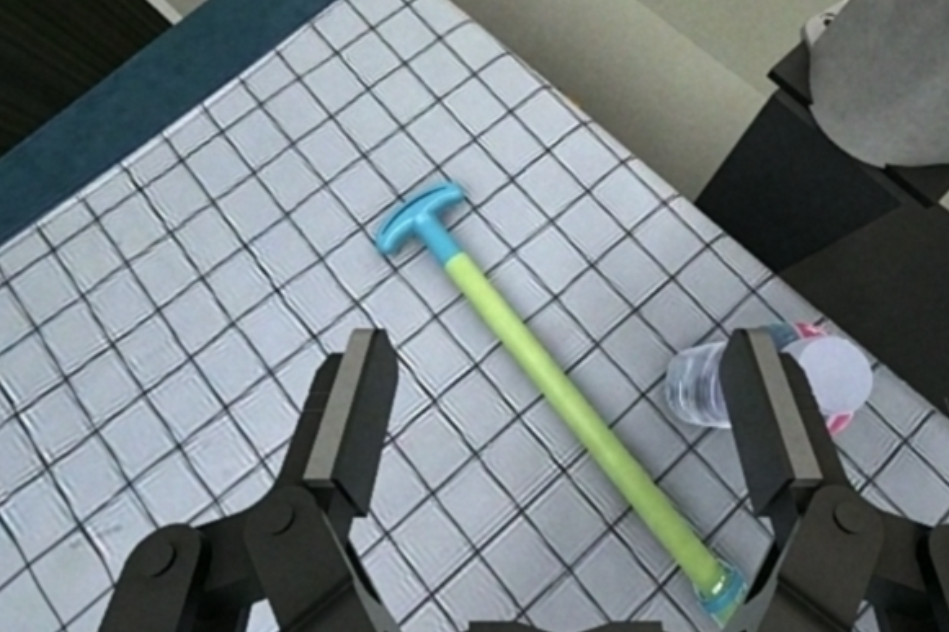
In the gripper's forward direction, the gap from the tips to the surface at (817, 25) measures thirty-eight centimetres.
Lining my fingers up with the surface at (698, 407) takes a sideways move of eight centimetres to the right.
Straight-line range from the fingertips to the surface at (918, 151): forty centimetres.
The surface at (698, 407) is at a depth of thirty centimetres.
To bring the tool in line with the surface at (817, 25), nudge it right.
